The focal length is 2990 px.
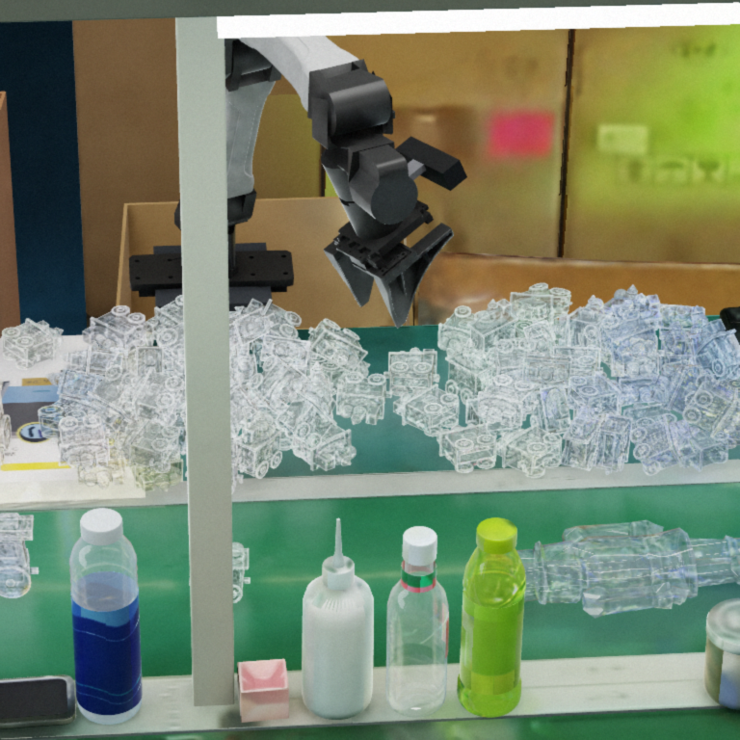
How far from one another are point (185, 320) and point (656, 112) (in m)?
2.04

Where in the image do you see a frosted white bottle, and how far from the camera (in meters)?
(330, 660), 2.914 meters

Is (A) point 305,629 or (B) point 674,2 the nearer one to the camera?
(B) point 674,2

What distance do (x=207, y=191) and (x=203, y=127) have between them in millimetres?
64

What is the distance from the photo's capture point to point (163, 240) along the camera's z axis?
440.3 cm

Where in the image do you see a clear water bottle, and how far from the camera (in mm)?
[422, 632], 2901 mm

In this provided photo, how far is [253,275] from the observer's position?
3.65 meters

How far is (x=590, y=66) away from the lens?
4.58 meters

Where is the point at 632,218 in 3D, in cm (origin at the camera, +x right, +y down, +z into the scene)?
(41.6, -24.0, 473.9)

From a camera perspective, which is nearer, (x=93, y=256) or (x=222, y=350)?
(x=222, y=350)

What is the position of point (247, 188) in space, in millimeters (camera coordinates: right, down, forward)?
(-146, -215, 3549)

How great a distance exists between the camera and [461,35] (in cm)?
453.6

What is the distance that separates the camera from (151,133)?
15.047ft

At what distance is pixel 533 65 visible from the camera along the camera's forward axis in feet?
15.01

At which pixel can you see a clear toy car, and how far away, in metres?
[538, 455], 3.296 metres

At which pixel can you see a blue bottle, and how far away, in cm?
(114,631), 288.0 cm

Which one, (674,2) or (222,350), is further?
(222,350)

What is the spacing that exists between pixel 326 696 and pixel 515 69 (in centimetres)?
183.2

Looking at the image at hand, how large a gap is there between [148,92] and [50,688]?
1731 mm

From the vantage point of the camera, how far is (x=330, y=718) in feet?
9.70

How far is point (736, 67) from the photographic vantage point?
4605 mm
